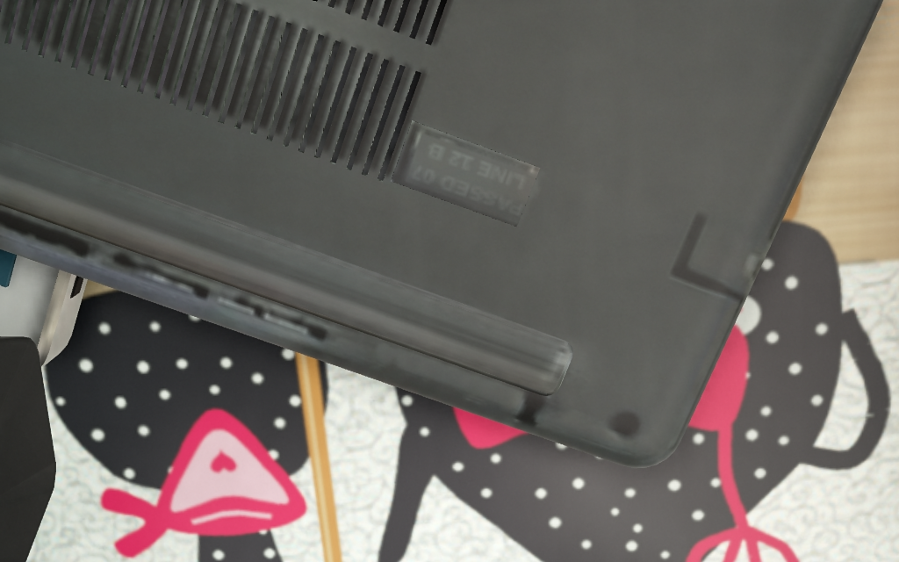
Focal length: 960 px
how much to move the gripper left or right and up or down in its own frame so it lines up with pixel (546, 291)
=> 10 millimeters right; 22 millimeters down
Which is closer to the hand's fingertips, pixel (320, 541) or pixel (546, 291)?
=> Pixel (546, 291)
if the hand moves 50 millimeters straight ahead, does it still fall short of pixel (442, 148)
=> Yes
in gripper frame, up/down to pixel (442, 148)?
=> 4 millimeters up
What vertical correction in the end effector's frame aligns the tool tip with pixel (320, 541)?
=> 91 millimeters down
